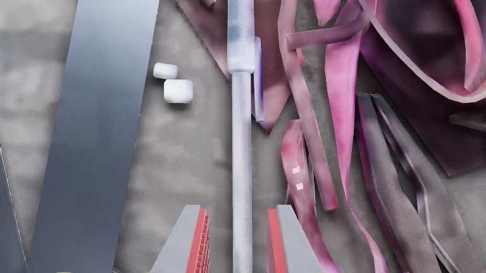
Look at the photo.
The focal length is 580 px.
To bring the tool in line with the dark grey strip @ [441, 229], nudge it right.
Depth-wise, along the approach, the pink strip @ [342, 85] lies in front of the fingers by forty millimetres.
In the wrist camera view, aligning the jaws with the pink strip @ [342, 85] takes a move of thirty-nine millimetres right and forty-six millimetres up.
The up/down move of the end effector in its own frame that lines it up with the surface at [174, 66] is fifty-three millimetres up.
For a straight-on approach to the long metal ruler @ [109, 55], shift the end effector forty-eight millimetres left and fifty-seven millimetres up.
